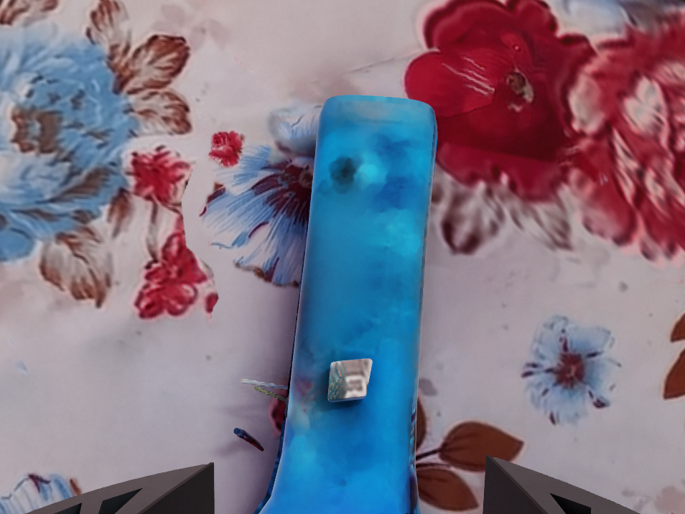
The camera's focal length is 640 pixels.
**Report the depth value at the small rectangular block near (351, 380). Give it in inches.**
6.6 in

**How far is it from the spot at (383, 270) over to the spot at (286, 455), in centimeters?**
5.8 cm

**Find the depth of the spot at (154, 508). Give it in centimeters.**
9.5 cm

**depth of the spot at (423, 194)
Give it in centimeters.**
19.1 cm

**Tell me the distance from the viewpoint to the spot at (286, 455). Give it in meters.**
0.175 m

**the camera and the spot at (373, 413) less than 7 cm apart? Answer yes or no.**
no

